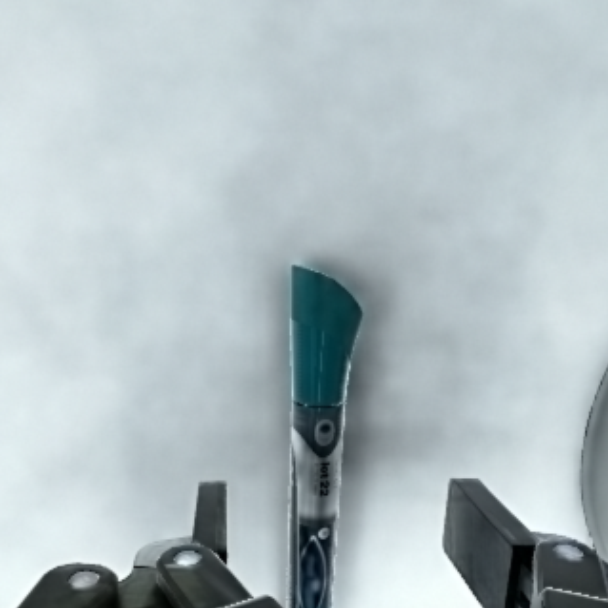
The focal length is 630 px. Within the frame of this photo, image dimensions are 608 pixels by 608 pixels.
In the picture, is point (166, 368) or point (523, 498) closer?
point (166, 368)

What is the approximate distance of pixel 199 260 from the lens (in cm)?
19.2

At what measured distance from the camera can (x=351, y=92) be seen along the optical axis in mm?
192

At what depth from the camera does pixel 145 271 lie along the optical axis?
0.190 m

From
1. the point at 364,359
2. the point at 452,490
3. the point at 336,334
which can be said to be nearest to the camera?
the point at 452,490

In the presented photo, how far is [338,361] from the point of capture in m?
0.182

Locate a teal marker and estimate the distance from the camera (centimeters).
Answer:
[317,561], 19.2 centimeters

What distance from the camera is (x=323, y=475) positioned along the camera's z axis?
0.614 ft

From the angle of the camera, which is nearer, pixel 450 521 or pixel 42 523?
pixel 450 521

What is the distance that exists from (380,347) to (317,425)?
3.5 cm

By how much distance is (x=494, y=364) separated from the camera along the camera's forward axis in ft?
0.683

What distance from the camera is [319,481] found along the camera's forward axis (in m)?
0.187

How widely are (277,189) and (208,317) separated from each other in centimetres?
4.3

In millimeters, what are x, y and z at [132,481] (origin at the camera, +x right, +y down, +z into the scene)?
(-57, 59, 198)

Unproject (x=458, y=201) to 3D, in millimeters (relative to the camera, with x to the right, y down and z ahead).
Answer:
(45, -29, 200)

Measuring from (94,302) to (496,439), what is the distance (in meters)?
0.139

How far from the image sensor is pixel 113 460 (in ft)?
0.644

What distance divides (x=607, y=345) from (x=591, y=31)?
91 millimetres
